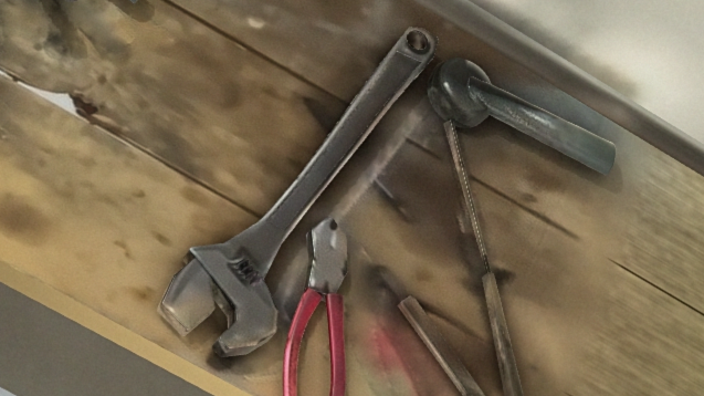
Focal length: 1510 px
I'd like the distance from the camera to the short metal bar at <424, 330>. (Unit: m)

1.23 meters

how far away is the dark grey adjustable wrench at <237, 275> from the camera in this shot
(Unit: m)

1.17 meters

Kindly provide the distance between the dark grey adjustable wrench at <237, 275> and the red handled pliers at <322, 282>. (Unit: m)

0.07 meters

